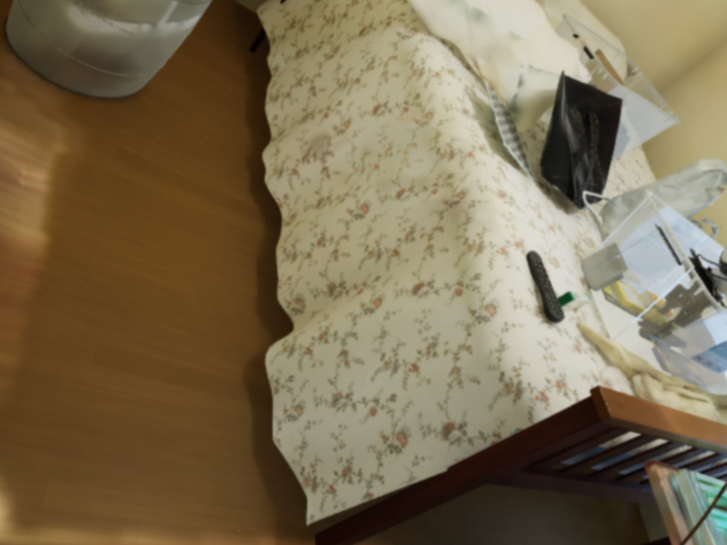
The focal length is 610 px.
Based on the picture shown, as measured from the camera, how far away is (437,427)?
4.395 feet

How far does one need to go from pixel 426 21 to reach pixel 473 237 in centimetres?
83.8

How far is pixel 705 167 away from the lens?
180.7 cm

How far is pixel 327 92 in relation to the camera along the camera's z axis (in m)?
2.10

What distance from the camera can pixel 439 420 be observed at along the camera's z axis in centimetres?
133.8

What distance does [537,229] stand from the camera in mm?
1574

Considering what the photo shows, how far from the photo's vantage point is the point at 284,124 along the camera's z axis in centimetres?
220.3

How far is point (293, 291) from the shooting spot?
70.56 inches

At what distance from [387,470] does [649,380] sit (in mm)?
647

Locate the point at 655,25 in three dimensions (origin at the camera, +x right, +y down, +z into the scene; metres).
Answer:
(1.456, -1.232, 3.028)

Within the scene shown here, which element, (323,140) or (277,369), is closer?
(277,369)

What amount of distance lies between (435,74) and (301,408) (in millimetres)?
1062

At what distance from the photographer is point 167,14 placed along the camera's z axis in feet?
5.47

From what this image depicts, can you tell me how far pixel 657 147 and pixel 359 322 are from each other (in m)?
2.43

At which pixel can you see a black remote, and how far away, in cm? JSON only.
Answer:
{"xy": [544, 285], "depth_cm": 137.6}

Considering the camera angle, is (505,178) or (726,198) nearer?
(505,178)

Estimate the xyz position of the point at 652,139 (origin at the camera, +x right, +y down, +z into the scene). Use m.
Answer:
(1.559, -0.716, 3.267)

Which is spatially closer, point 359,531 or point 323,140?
point 359,531

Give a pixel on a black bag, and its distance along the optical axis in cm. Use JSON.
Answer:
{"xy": [572, 155], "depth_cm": 174.1}

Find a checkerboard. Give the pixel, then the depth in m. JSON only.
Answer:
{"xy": [503, 124], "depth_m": 1.758}
